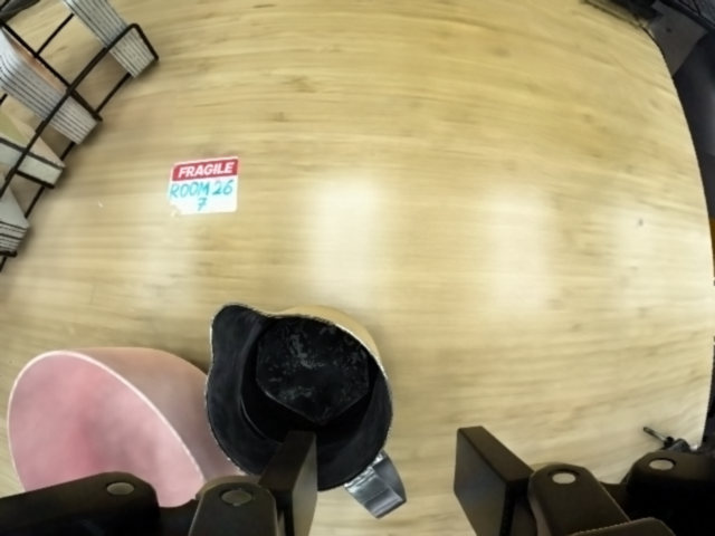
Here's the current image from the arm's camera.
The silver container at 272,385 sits 190 mm from the camera.
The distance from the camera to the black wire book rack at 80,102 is 175 mm.
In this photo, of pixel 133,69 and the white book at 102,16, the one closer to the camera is the white book at 102,16.
